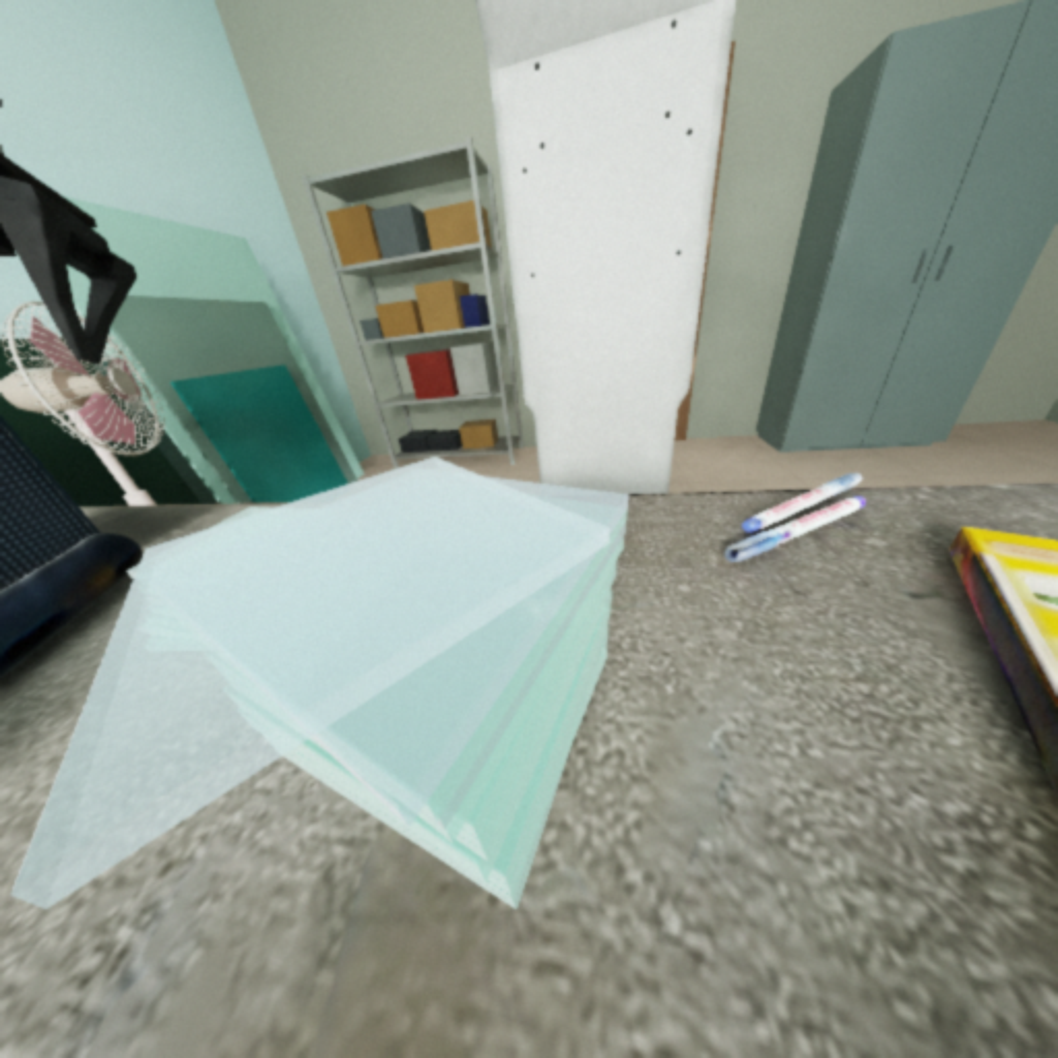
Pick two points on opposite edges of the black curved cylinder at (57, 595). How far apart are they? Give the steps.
Physical span ≈ 3.9 cm
Opposite edges: (37, 570), (75, 617)
Span in pixels = √((75 - 37)² + (617 - 570)²) = 60 px
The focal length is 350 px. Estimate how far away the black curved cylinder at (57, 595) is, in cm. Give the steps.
Depth = focal length · physical span / span in pixels = 350 · 3.9 / 60 = 22.8 cm
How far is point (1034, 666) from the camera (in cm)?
13.2
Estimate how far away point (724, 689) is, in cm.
15.3
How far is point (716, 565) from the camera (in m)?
0.23
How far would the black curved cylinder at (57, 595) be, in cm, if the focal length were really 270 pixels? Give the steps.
Depth = focal length · physical span / span in pixels = 270 · 3.9 / 60 = 17.6 cm
